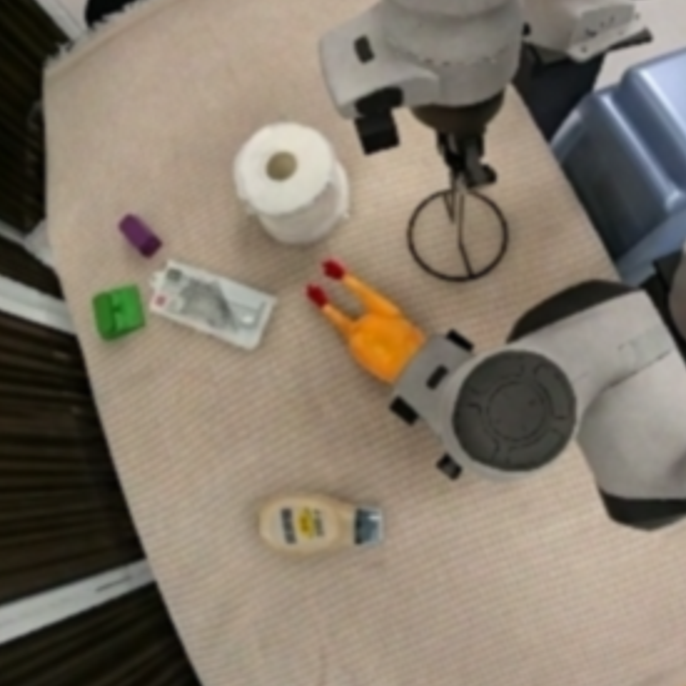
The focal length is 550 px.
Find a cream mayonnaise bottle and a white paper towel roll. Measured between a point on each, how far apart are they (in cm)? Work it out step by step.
Cream mayonnaise bottle: pixel (310, 537), depth ≈ 61.2 cm
White paper towel roll: pixel (300, 210), depth ≈ 62.6 cm
Offset in the image plane ≈ 38.2 cm
Depth offset = 62.6 − 61.2 = 1.4 cm
Distance = √(offset in the image plane² + depth offset²) = √(38.2² + 1.4²) = 38.2 cm
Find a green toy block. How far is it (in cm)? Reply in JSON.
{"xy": [125, 305], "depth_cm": 71.1}
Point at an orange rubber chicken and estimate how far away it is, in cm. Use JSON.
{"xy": [392, 350], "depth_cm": 62.1}
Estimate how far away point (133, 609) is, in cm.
88.4
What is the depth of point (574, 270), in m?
0.68
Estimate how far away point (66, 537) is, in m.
0.83
